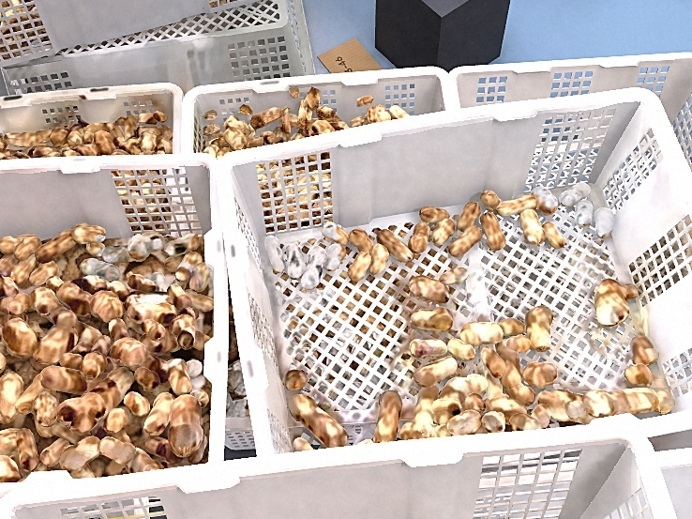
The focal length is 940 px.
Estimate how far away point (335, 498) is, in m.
0.715
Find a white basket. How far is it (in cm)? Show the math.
Pixel: (423, 489)
Edge pixels: (16, 488), (666, 488)
Apparent span = 666 - 16 = 650 px
Real span: about 45.9 cm
Distance from the camera = focal length * real span / apparent span = 940 * 45.9 / 650 = 66.4 cm
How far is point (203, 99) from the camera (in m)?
1.275
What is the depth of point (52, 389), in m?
0.964
